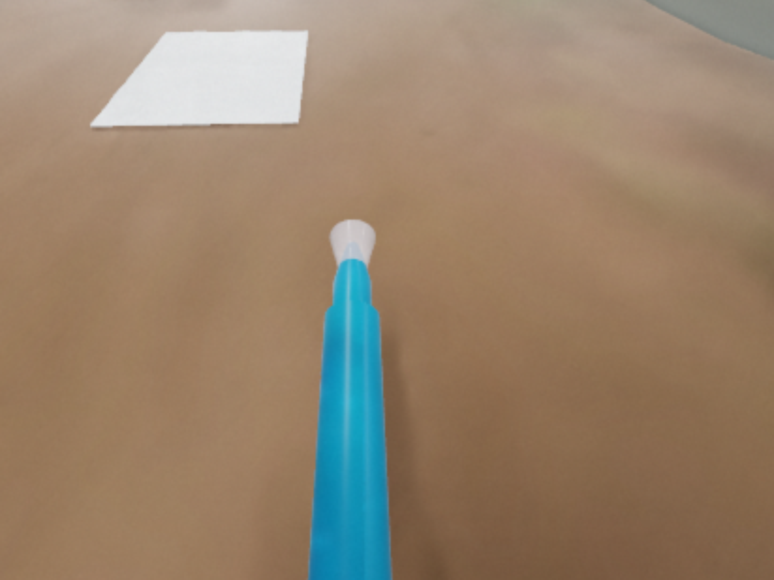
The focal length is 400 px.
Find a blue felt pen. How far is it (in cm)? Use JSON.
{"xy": [352, 449], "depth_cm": 7.9}
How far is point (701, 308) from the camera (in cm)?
25.7
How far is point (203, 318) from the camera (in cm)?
25.0
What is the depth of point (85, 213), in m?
0.318
